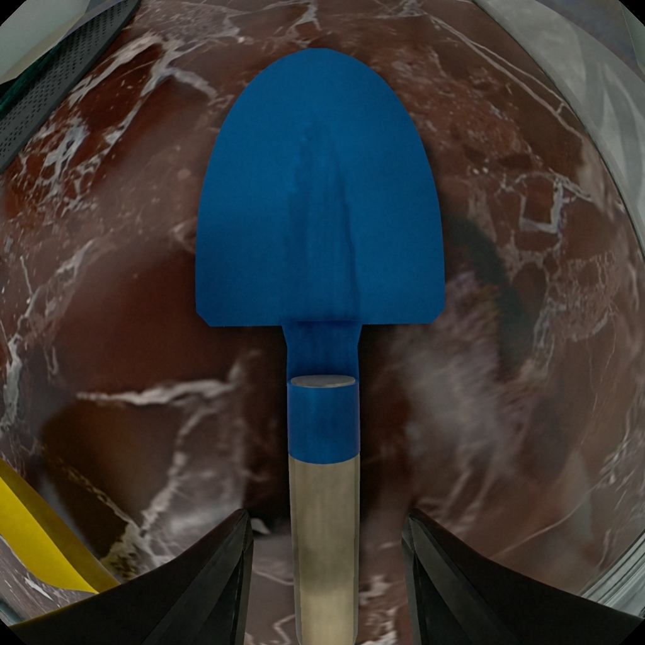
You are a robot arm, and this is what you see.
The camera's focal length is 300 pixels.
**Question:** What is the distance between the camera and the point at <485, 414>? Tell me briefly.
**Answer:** Close to 0.078 metres.

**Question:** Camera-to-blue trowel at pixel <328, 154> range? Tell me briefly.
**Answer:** About 0.073 metres.

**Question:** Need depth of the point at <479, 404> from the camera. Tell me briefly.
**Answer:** Maybe 0.078 metres.

